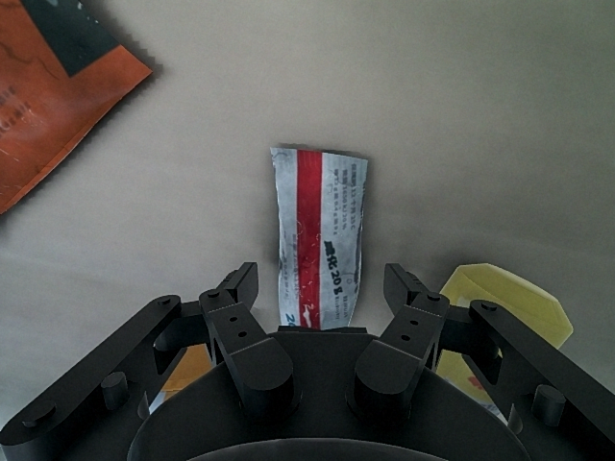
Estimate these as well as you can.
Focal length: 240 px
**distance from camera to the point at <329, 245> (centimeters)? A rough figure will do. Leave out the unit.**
15

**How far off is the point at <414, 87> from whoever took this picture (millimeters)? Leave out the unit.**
133

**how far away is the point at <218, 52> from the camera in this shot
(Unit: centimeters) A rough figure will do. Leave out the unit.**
13

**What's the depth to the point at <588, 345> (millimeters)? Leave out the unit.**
180

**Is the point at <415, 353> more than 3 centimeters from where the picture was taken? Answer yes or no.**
yes

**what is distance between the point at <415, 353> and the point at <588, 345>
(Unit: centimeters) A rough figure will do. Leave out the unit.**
22

